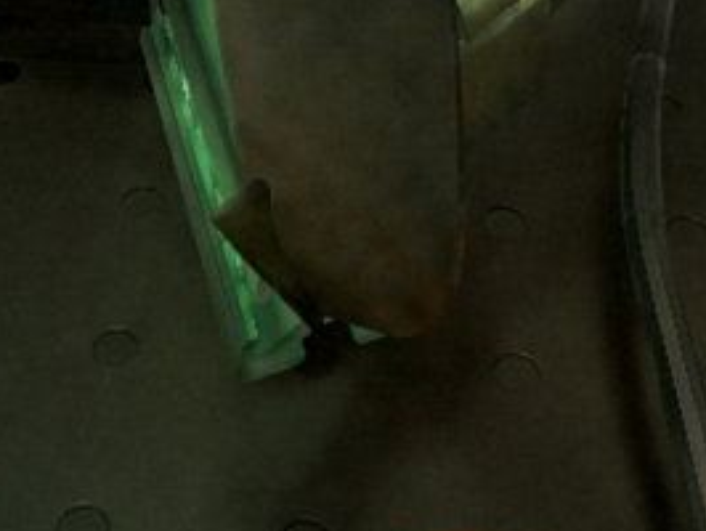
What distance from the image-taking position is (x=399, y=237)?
11.3 centimetres

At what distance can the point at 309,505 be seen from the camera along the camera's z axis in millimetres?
161

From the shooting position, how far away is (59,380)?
0.169 meters

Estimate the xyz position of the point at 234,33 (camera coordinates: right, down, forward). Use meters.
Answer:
(-0.010, -0.019, 0.109)

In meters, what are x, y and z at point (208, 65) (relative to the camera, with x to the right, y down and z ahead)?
(-0.019, -0.026, 0.173)

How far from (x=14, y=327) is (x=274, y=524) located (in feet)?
0.144

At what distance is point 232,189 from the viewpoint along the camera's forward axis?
0.164 metres

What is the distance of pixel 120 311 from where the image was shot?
177mm

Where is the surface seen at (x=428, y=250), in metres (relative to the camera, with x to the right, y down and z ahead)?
(0.006, -0.001, 0.112)

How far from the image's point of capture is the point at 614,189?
19.6cm

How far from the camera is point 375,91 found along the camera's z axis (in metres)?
0.104

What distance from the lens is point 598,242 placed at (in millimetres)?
190

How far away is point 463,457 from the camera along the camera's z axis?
0.166m
